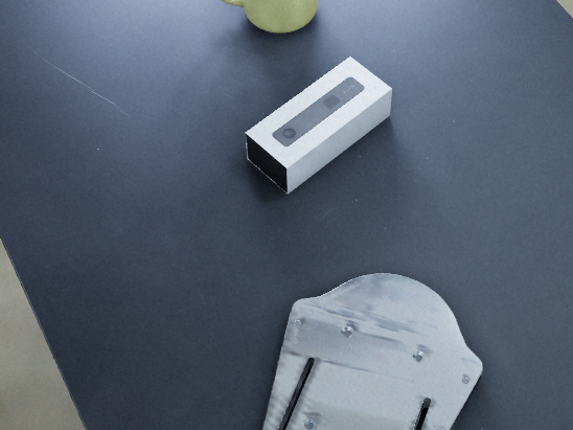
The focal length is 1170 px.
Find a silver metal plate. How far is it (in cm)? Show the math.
Location: (405, 336)
Edge pixels: (277, 366), (482, 366)
Apparent size = 482 - 277 = 205 px
True size ≈ 18.9 cm
Depth = focal length * true size / apparent size = 1170 * 18.9 / 205 = 107.9 cm
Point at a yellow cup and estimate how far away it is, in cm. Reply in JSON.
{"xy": [295, 15], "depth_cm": 133.2}
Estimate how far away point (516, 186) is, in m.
1.226
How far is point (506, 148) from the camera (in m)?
1.258
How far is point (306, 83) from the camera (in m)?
1.311
